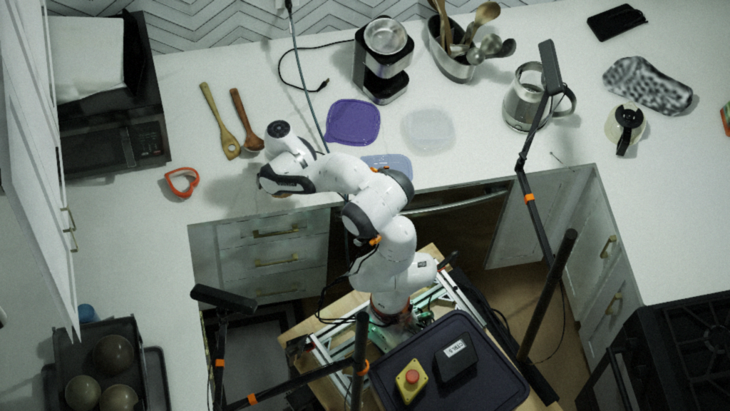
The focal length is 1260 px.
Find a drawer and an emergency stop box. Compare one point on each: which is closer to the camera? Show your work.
Drawer: pixel (274, 250), depth ≈ 424.6 cm
Emergency stop box: pixel (413, 373), depth ≈ 363.6 cm
Compare the depths: 363.6 < 424.6
Answer: emergency stop box
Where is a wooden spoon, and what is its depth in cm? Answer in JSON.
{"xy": [490, 9], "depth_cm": 400.0}
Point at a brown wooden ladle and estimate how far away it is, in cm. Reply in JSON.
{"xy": [257, 143], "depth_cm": 404.8}
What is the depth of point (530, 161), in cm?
408.1
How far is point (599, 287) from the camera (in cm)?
441.0
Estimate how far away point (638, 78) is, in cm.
415.5
